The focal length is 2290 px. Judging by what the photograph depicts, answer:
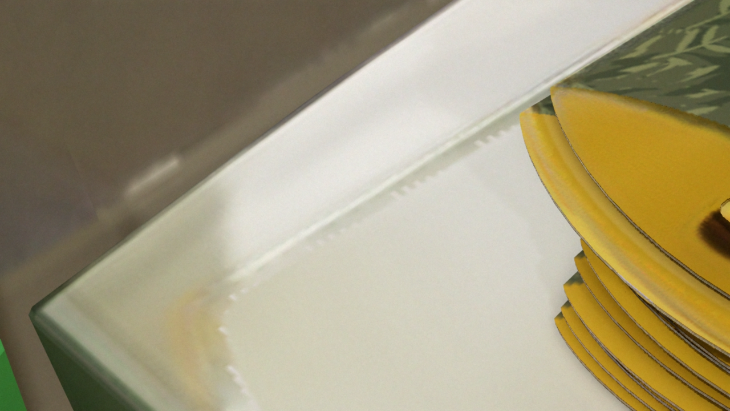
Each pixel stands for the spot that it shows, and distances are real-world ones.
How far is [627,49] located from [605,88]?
0.016 m

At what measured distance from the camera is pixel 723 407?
19.51 inches

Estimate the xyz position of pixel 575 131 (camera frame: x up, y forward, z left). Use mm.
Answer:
(17, 526, -48)

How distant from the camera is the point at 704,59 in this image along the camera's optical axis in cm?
53.7

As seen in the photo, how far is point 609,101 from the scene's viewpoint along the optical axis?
1.745 feet

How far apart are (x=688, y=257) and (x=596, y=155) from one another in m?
0.042

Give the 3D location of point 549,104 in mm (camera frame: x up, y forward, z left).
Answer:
(24, 541, -44)

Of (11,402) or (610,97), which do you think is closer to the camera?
(11,402)

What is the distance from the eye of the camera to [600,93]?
0.535 meters

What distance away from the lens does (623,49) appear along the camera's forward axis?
54.6cm

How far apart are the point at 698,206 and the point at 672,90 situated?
4.2 cm

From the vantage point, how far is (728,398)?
1.625 ft

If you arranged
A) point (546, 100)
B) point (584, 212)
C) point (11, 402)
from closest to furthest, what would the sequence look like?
point (11, 402) < point (584, 212) < point (546, 100)

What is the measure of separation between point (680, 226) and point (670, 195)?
11 millimetres

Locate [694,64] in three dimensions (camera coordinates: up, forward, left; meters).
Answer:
(0.033, 0.537, -0.077)

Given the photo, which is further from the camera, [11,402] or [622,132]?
[622,132]

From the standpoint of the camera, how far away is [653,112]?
1.726 ft

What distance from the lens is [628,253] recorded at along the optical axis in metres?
0.496

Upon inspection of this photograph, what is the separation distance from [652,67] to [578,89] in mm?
19

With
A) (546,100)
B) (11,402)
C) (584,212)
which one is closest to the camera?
(11,402)

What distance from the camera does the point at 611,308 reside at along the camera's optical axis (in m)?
0.525

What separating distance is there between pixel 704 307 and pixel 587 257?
0.057 metres
